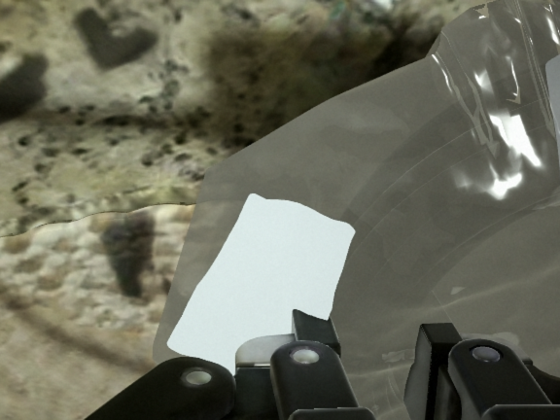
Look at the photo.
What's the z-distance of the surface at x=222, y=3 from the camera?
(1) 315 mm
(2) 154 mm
2
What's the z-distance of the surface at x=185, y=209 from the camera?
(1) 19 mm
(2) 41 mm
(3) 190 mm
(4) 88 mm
3
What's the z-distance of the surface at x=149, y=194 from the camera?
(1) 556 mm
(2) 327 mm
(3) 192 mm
3
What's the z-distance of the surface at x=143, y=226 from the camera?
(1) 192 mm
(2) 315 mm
1
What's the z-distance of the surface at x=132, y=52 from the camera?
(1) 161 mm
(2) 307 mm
1
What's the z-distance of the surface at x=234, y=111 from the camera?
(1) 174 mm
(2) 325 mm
1
